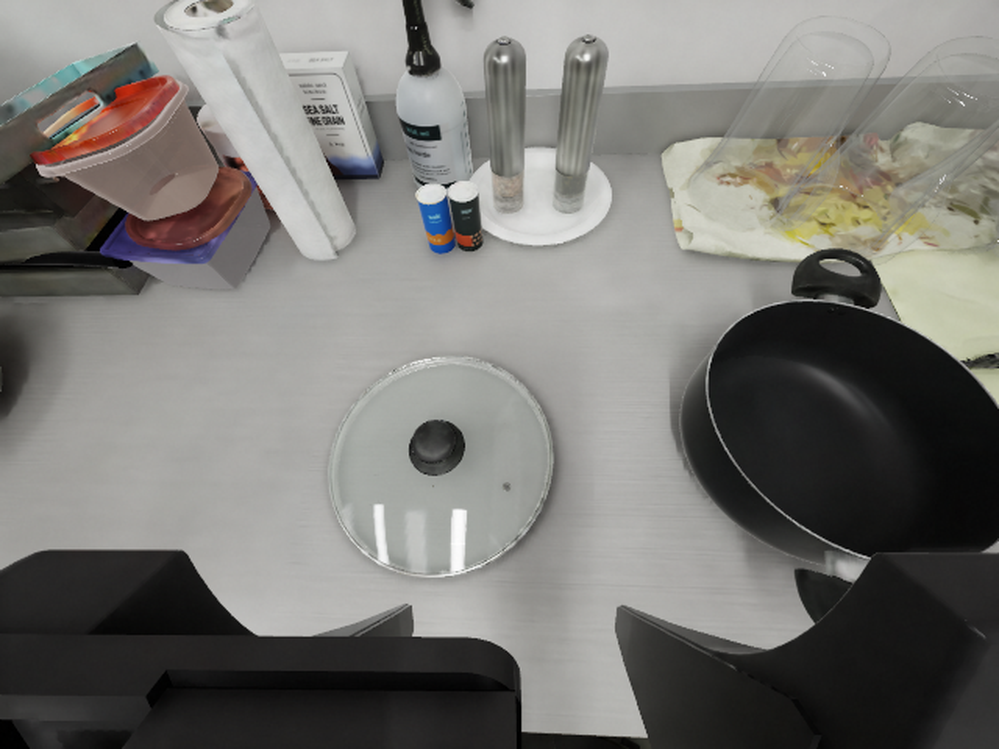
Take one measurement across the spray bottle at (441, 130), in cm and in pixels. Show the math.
Real size ≈ 9.6 cm
Endpoints: (403, 135), (467, 127)
Apparent size = sqrt((467 - 403)^2 + (135 - 127)^2) = 64 px
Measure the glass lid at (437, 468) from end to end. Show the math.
Real size ≈ 24.3 cm
Endpoints: (358, 549), (522, 384)
Apparent size = sqrt((522 - 358)^2 + (549 - 384)^2) = 233 px
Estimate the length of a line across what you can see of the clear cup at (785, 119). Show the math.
Real size ≈ 12.7 cm
Endpoints: (749, 95), (839, 155)
Apparent size = sqrt((839 - 749)^2 + (155 - 95)^2) = 108 px
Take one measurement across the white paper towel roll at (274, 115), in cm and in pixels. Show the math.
Real size ≈ 9.0 cm
Endpoints: (231, 143), (299, 100)
Apparent size = sqrt((299 - 231)^2 + (143 - 100)^2) = 80 px
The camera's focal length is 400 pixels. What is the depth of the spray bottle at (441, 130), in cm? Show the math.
Depth = focal length * real size / apparent size = 400 * 9.6 / 64 = 60.0 cm
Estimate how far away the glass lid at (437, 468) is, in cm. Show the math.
Depth = focal length * real size / apparent size = 400 * 24.3 / 233 = 41.7 cm
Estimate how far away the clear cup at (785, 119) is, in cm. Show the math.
Depth = focal length * real size / apparent size = 400 * 12.7 / 108 = 47.0 cm
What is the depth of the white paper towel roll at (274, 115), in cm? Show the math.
Depth = focal length * real size / apparent size = 400 * 9.0 / 80 = 45.0 cm
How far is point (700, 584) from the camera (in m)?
0.38
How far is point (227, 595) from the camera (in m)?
0.39
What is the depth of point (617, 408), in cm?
46.4
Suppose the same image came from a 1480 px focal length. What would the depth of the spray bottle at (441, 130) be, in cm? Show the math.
Depth = focal length * real size / apparent size = 1480 * 9.6 / 64 = 222.0 cm
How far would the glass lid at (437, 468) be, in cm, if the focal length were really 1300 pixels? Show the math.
Depth = focal length * real size / apparent size = 1300 * 24.3 / 233 = 135.6 cm
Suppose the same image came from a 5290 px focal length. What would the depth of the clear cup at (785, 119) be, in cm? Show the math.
Depth = focal length * real size / apparent size = 5290 * 12.7 / 108 = 622.1 cm
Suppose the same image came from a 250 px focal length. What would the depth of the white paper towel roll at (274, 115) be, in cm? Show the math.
Depth = focal length * real size / apparent size = 250 * 9.0 / 80 = 28.1 cm
